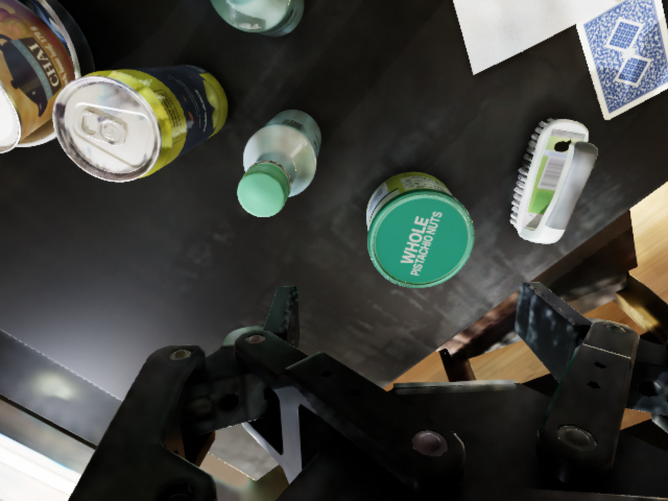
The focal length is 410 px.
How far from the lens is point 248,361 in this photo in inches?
4.09

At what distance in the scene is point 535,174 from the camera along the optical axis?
34.4cm

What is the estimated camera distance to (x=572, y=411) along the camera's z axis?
0.075 m

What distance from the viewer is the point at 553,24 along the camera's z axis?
31.7 cm

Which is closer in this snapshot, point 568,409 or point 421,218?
point 568,409

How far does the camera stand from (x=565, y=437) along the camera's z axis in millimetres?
69

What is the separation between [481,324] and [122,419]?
78.8 centimetres

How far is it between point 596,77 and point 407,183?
0.588 ft

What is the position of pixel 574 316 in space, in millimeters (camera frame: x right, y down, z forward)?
(75, 21, 125)

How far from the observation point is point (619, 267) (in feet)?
2.414

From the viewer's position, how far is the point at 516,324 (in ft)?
0.520

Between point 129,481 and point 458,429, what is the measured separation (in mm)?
60

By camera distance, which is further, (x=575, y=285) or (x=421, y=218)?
(x=575, y=285)

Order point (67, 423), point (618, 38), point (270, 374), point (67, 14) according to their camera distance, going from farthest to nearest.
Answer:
point (67, 423)
point (618, 38)
point (67, 14)
point (270, 374)

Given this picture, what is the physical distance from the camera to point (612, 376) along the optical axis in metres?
0.085

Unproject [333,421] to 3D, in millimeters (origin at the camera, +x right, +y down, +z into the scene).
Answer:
(0, 33, 80)

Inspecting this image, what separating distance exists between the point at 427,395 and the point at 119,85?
0.214 metres

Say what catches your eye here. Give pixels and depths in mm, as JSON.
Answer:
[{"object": "card", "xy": [645, 66], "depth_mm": 329}, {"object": "bottle", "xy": [295, 152], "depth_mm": 258}, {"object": "scrub brush", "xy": [552, 159], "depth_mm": 338}, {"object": "green container", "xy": [440, 234], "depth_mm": 332}, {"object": "can", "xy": [150, 116], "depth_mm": 224}]
